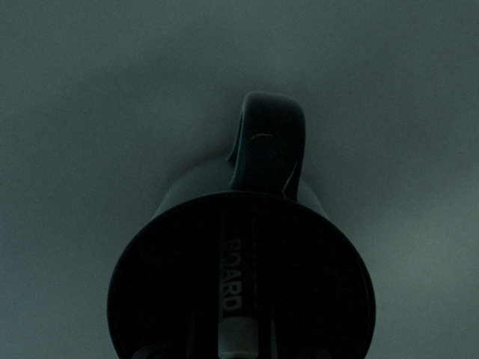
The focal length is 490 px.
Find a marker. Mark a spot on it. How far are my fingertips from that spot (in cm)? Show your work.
Where the fingertips would meet: at (232, 322), depth ~ 20.4 cm
Marker: at (238, 324), depth ~ 20.5 cm
Ahead = object depth - fingertip depth = 20.5 - 20.4 = 0.1 cm
Right of the fingertips ~ 0.2 cm
Down from the fingertips ~ 0.1 cm
Straight-line distance = sqrt(ahead**2 + right**2 + down**2) = sqrt(0.1**2 + 0.2**2 + 0.1**2) = 0.2 cm
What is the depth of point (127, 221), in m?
0.278
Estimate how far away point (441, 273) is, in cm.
28.6
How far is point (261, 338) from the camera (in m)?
0.249
